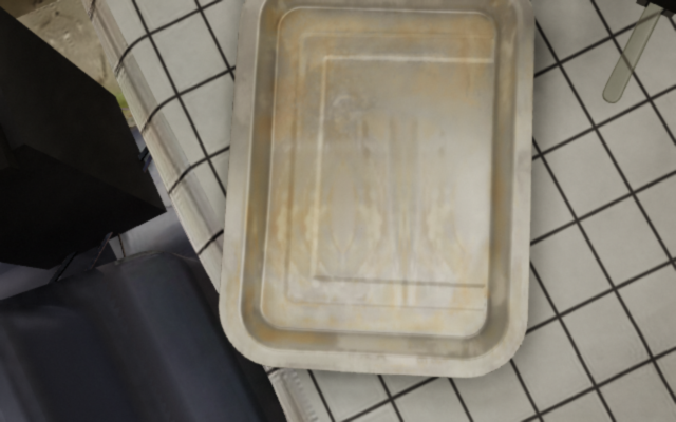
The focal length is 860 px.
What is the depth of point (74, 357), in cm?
61.9
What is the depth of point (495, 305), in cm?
51.8
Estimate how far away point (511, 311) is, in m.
0.51
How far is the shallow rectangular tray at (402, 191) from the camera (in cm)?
52.9
